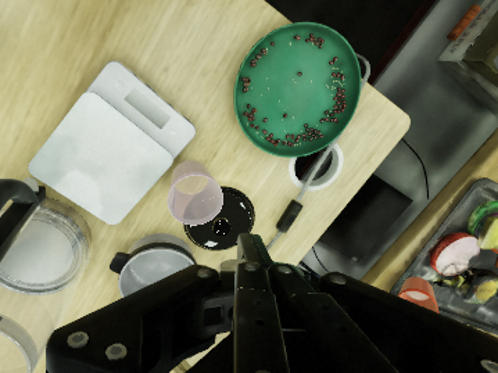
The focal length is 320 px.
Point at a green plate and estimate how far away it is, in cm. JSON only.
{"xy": [282, 70], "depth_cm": 45.6}
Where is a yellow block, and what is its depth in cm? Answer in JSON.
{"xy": [495, 233], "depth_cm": 67.5}
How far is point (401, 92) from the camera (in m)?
1.254
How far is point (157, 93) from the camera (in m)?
0.438
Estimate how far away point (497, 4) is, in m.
1.105
